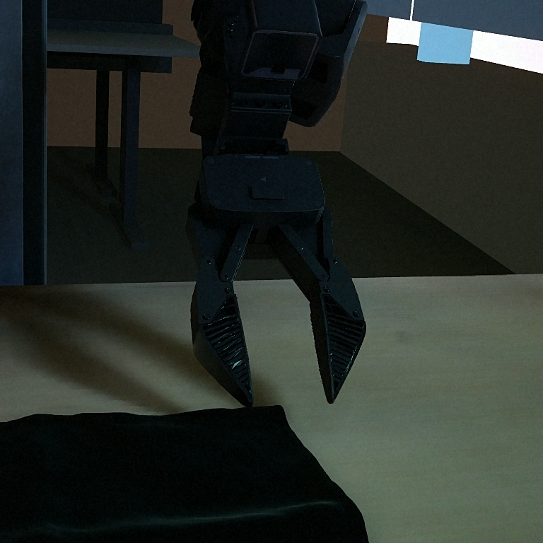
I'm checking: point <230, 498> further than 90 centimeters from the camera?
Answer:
Nope.
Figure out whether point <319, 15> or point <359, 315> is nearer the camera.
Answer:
Point <359, 315>.
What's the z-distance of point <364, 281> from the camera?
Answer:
Approx. 89 centimeters.
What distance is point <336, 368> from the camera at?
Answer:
Approx. 58 centimeters.
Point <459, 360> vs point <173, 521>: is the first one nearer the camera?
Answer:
Nope.
